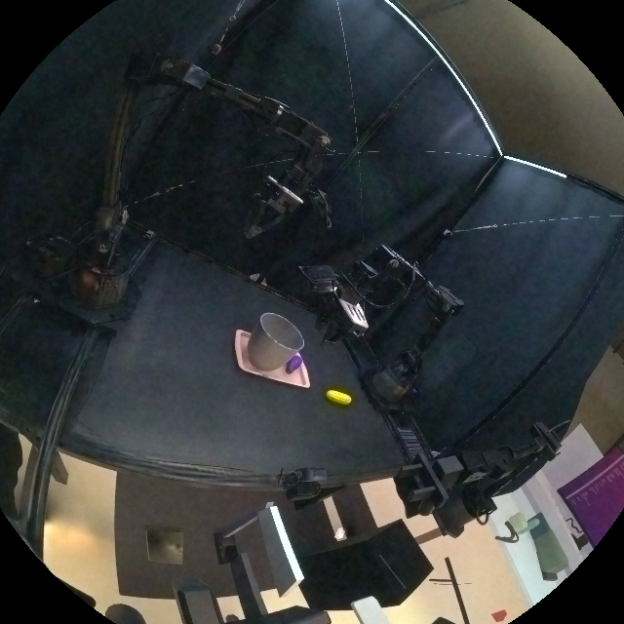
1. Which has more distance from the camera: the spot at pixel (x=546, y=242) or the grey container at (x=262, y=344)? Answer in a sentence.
The spot at pixel (x=546, y=242), it's more distant.
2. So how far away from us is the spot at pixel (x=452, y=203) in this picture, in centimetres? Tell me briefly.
Roughly 101.5 cm.
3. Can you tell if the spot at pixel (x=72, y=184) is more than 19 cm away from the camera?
yes
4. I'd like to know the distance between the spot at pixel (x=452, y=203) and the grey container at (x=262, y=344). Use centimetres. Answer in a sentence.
I'd say 108.9 cm.
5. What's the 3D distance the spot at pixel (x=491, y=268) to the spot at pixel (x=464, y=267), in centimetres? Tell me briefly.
Approximately 12.5 cm.
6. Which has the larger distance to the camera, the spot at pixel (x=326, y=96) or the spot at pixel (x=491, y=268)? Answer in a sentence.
The spot at pixel (x=491, y=268) is deeper.
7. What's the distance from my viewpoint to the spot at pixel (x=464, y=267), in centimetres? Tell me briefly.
95.1 cm or so.
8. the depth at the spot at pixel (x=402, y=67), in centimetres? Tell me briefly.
Close to 59.8 cm.
